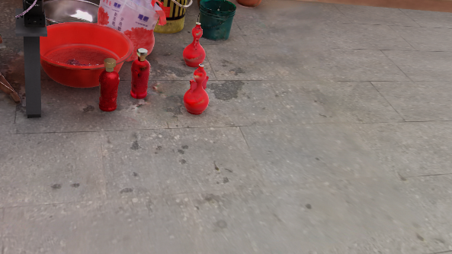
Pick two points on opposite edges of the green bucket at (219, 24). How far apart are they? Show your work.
Physical size: about 19.0 cm
Opposite edges: (199, 17), (232, 21)
Size in the image = sqrt((232 - 199)^2 + (21 - 17)^2) = 33 px
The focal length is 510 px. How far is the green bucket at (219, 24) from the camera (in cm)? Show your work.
Depth = focal length * physical size / size in the image = 510 * 19.0 / 33 = 293.6 cm
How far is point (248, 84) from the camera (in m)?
2.67
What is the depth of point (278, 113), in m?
2.48
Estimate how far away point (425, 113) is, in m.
2.76
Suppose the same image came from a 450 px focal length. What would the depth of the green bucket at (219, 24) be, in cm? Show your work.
Depth = focal length * physical size / size in the image = 450 * 19.0 / 33 = 259.1 cm
